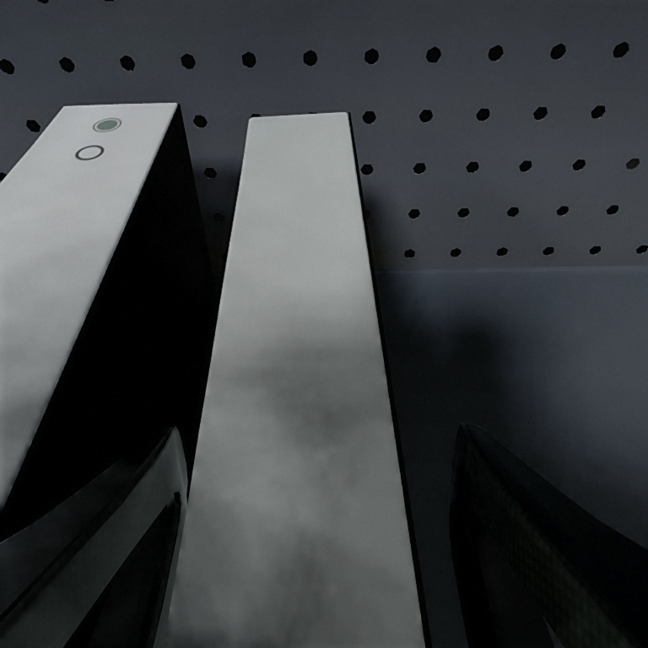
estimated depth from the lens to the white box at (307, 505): 7.5 centimeters.
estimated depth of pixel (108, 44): 20.5 centimeters.
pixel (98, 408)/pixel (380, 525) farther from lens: Pixel (98, 408).
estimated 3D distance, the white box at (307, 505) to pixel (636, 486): 15.8 centimeters.
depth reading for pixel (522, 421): 20.0 centimeters.
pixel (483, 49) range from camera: 20.6 centimeters.
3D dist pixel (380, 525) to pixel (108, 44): 21.6 centimeters.
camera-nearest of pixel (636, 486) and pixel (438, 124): Pixel (636, 486).
